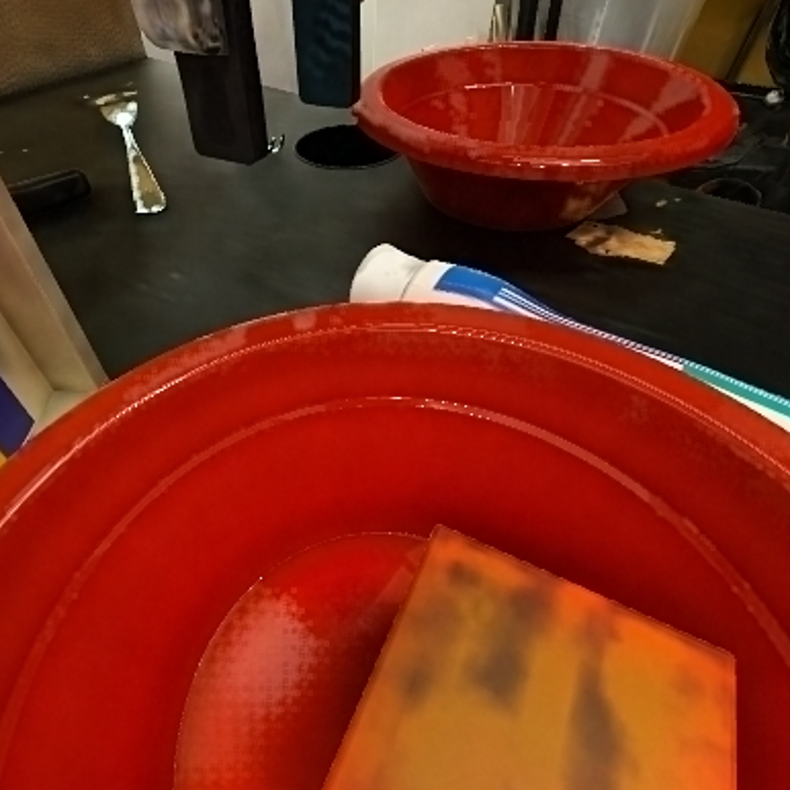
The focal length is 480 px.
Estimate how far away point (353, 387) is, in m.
0.121
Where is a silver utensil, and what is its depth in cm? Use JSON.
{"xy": [144, 191], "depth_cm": 27.5}
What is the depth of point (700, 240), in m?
0.229
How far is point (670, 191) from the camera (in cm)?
26.3
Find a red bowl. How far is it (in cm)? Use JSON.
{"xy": [537, 152], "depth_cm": 18.1}
